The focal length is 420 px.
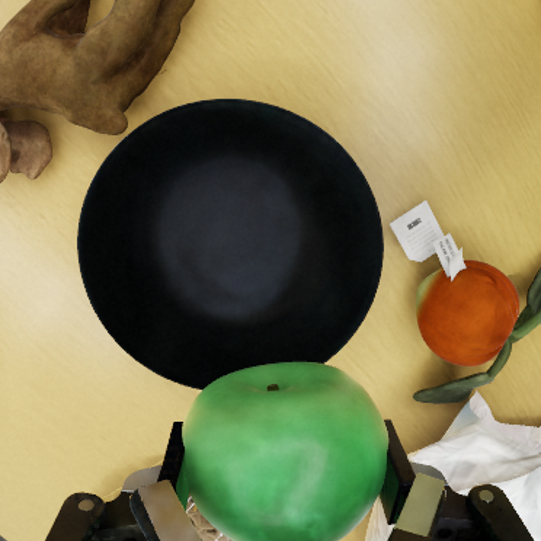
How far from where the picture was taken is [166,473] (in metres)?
0.122

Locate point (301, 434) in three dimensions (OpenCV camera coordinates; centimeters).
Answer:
(1.0, 4.9, 12.0)

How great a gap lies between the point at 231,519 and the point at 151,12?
24.7 cm

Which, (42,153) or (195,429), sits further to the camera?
(42,153)

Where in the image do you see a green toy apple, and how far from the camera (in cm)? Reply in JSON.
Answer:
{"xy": [309, 451], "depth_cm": 11.8}

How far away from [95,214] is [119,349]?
12.8 centimetres

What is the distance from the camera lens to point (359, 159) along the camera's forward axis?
0.909 feet

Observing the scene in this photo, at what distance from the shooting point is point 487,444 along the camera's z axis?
0.252 meters

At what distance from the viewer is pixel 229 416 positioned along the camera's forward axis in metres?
0.128

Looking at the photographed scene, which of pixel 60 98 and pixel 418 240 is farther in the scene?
pixel 418 240

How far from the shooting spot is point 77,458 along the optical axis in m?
0.346

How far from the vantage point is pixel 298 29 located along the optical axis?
24.9 cm

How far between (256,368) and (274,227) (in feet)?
0.453

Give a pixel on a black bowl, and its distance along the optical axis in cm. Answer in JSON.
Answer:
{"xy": [255, 210], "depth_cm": 28.1}

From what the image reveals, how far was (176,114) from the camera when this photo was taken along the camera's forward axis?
0.207 meters

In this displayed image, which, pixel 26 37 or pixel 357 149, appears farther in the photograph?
pixel 357 149

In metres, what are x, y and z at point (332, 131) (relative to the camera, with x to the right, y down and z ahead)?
(0.041, -0.093, 0.271)

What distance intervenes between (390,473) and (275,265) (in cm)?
18.4

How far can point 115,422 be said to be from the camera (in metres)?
0.333
